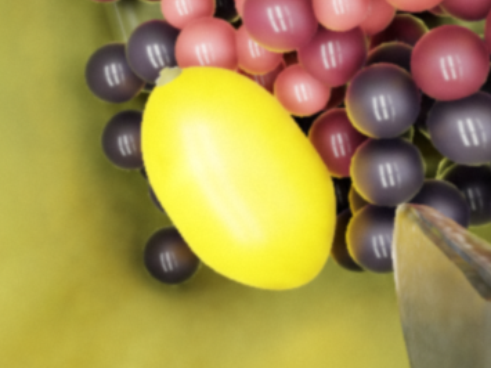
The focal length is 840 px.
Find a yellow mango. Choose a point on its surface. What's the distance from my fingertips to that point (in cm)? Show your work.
Where the fingertips would meet: pixel (157, 190), depth: about 14.7 cm
Yellow mango: pixel (255, 162), depth: about 24.4 cm
Ahead = object depth - fingertip depth = 24.4 - 14.7 = 9.7 cm
Right of the fingertips: about 2.4 cm
Down from the fingertips: about 0.0 cm
Straight-line distance = sqrt(ahead^2 + right^2 + down^2) = sqrt(9.7^2 + 2.4^2 + 0.0^2) = 10.0 cm
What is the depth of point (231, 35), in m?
0.265
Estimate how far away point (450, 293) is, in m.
0.122
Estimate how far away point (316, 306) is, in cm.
28.4
